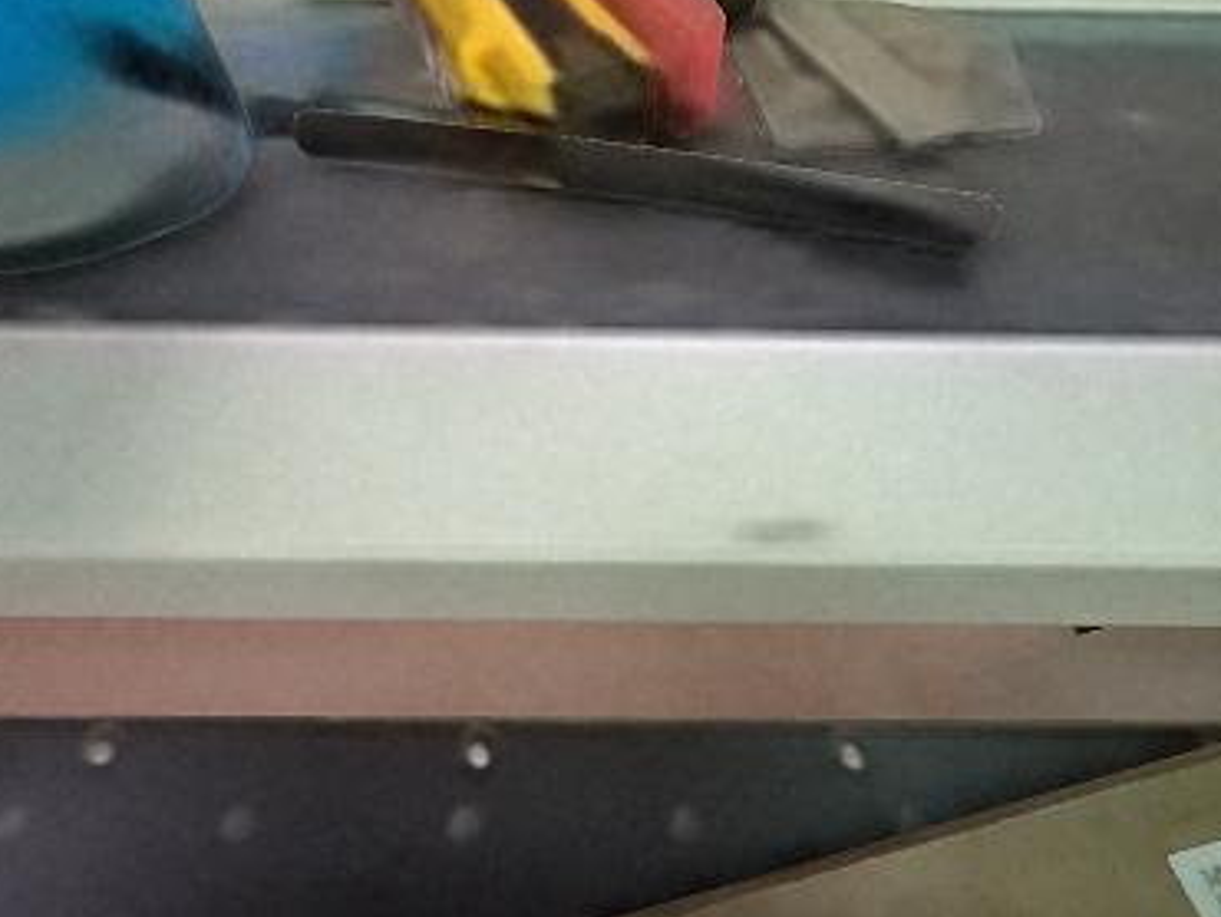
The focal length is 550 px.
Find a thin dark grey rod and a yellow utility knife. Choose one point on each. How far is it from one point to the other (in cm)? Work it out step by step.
Thin dark grey rod: at (882, 199), depth ≈ 9.4 cm
Yellow utility knife: at (499, 8), depth ≈ 10.9 cm
Gap in the image plane ≈ 8.3 cm
Depth gap = 10.9 − 9.4 = 1.5 cm
Total distance = √(gap in the image plane² + depth gap²) = √(8.3² + 1.5²) = 8.4 cm
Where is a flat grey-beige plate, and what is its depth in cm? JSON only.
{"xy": [968, 94], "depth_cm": 12.1}
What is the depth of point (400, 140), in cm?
10.1
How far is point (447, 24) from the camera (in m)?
0.105
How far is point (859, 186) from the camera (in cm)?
9.4
